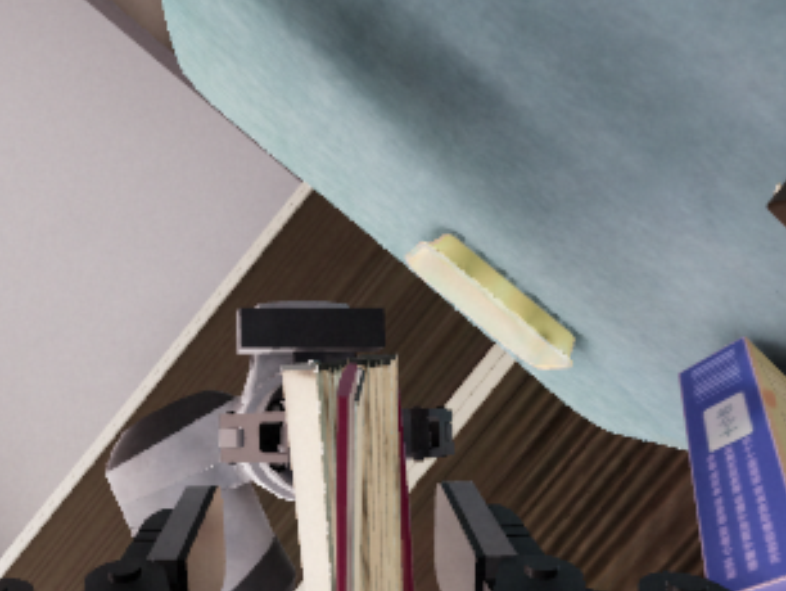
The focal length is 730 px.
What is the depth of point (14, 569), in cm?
144.2
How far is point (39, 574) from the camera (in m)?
1.42
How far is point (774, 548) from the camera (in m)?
0.34
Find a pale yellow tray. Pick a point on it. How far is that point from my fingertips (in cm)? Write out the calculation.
Where the fingertips would meet: at (329, 536), depth ≈ 15.0 cm
Pale yellow tray: at (522, 317), depth ≈ 69.6 cm
Forward = object depth - fingertip depth = 69.6 - 15.0 = 54.6 cm
Right of the fingertips ≈ 21.1 cm
Down from the fingertips ≈ -10.7 cm
Distance = sqrt(forward^2 + right^2 + down^2) = sqrt(54.6^2 + 21.1^2 + (-10.7)^2) = 59.5 cm
